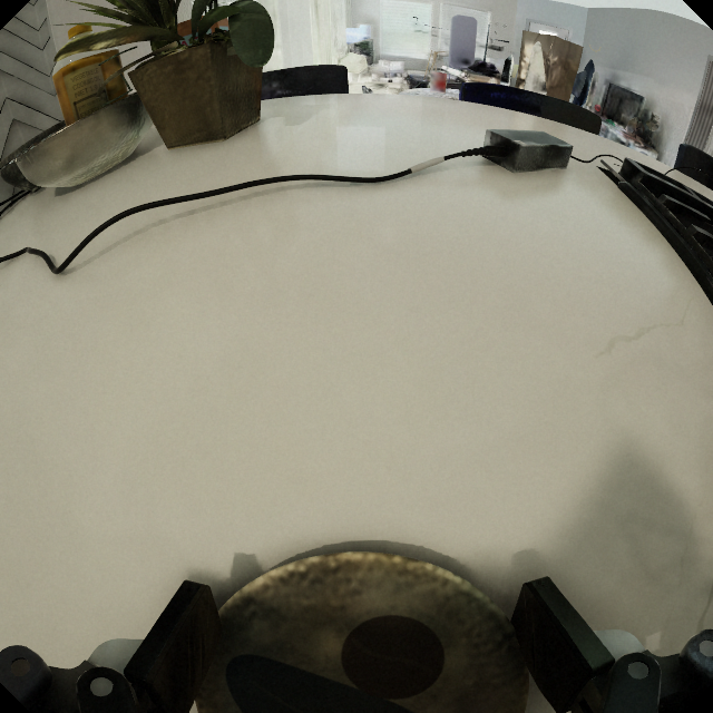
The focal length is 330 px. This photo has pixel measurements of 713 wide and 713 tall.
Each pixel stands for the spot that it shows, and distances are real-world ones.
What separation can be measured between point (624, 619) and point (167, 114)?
0.605m

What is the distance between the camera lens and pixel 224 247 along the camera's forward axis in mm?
193

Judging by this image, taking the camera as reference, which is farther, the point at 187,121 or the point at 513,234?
the point at 187,121

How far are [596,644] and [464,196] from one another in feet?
0.877

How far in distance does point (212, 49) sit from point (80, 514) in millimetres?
442

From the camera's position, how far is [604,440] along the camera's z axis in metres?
0.111

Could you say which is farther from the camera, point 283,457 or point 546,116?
point 546,116

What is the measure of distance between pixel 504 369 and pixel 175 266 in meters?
0.196

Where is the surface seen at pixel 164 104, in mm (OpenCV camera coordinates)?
(-255, -334, 299)

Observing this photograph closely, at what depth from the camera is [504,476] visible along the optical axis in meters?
0.107

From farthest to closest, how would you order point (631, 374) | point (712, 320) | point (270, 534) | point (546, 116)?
point (546, 116)
point (712, 320)
point (631, 374)
point (270, 534)

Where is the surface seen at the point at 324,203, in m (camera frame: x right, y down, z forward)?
(-0.023, -0.110, 0.221)

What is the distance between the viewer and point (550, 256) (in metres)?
0.184

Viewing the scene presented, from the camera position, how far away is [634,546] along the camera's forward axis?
8.2 centimetres

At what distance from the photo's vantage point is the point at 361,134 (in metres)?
0.331

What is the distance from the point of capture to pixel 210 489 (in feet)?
0.348

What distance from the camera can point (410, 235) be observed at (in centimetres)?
19.3
